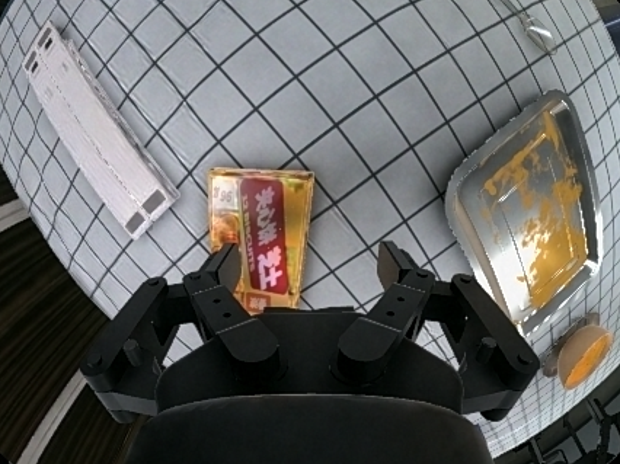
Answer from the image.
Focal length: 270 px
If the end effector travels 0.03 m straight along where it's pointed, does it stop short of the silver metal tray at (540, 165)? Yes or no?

Yes.

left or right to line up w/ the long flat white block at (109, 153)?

Left.

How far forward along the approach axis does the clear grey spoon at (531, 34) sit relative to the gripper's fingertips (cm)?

About 5.6 cm, forward only.

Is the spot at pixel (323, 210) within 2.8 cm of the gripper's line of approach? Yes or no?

Yes.

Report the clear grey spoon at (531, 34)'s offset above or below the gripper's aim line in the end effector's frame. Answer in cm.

The TCP, moving up or down in the gripper's frame to center on the clear grey spoon at (531, 34), needs to go 19.1 cm up.

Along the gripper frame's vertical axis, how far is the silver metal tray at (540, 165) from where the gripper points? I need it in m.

The up/down move of the end effector in its own frame that lines it up with the silver metal tray at (540, 165) is 0.064 m up.

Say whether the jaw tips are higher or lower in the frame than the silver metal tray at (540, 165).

The jaw tips are lower in the frame.

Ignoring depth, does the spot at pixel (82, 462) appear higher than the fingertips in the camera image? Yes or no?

No.

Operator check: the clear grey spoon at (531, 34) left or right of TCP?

Right, that's it.

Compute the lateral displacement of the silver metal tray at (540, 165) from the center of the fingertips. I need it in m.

0.218 m right to line up with the silver metal tray at (540, 165).

